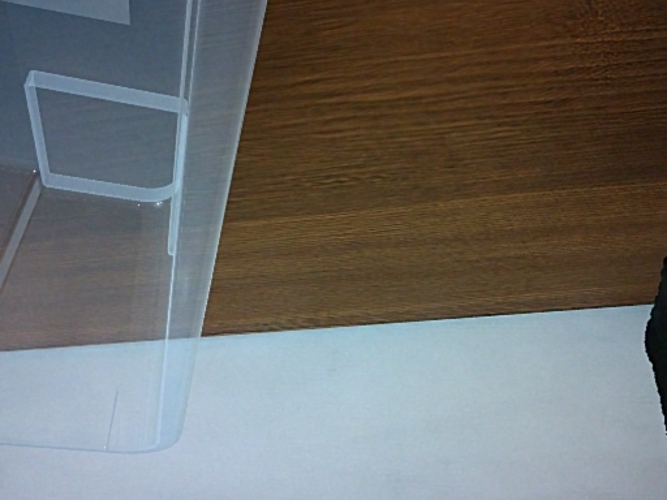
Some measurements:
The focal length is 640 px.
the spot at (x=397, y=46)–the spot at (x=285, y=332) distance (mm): 278
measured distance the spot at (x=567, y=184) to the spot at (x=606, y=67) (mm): 80
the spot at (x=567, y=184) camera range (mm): 344
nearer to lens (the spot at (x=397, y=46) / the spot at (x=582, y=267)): spot at (x=397, y=46)
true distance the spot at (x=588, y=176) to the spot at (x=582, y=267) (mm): 96
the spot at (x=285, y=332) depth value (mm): 494
